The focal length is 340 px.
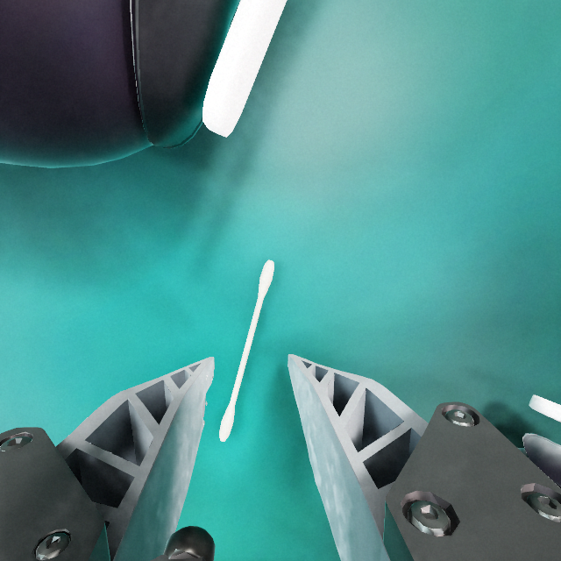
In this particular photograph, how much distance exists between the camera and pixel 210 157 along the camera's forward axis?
0.12 metres

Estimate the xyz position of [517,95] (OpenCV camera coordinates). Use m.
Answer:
(0.092, -0.072, 0.133)

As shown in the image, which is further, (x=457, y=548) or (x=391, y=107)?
(x=391, y=107)

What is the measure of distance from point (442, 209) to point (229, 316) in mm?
93

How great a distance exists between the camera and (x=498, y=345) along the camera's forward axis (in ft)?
0.46

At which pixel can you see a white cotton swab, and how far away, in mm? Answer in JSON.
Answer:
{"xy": [227, 419], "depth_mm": 128}

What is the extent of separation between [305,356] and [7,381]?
4.34 inches

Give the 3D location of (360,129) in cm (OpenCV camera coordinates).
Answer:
(3.0, -5.7, 12.9)

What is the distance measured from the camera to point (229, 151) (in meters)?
0.13

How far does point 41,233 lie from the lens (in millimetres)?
122

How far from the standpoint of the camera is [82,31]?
50mm

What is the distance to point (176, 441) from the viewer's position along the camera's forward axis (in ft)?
0.23

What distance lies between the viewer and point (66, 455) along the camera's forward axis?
5.9 centimetres

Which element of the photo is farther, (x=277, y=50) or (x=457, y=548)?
(x=277, y=50)

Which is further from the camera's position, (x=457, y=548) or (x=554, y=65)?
(x=554, y=65)

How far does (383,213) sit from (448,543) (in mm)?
112

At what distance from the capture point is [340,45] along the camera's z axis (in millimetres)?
126

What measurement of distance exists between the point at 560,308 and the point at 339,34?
139mm
